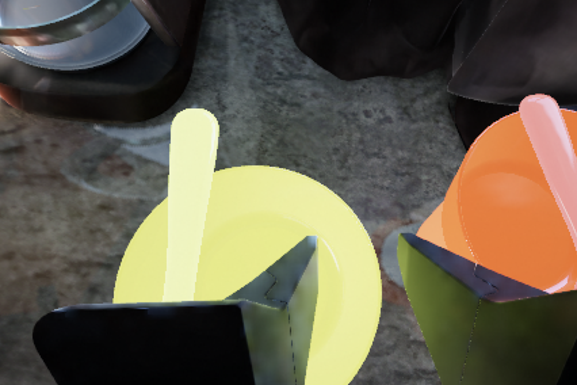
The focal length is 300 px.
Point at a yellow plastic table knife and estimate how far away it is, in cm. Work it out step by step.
Location: (186, 147)
Edges: (168, 204), (207, 206)
Size in pixels = sqrt((207 - 168)^2 + (206 - 204)^2) = 39 px
Physical size: about 1.7 cm
Distance from the camera = focal length * physical size / size in pixels = 300 * 1.7 / 39 = 13.1 cm
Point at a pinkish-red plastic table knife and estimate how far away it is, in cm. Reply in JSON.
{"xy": [572, 201], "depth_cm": 14.6}
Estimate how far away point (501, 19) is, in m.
0.23
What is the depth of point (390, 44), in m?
0.31
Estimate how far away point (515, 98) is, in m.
0.28
